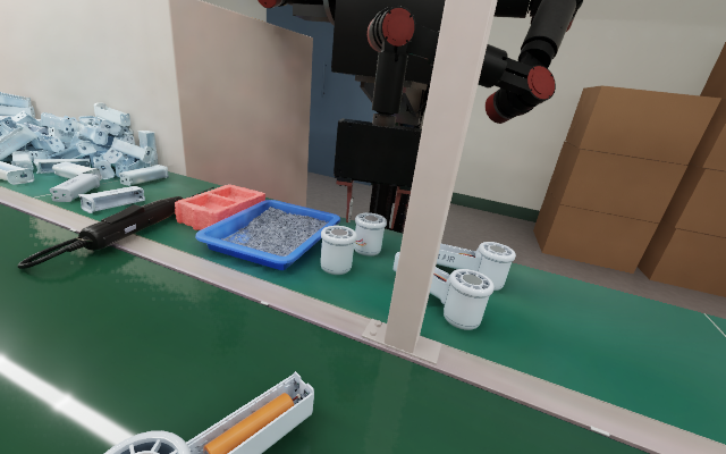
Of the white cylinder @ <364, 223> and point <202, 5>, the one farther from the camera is point <202, 5>.
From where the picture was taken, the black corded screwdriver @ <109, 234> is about 50.7 centimetres away.
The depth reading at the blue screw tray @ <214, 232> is 56.4 centimetres.
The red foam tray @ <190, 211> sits 60.6 centimetres from the camera.
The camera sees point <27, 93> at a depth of 105.9 centimetres.
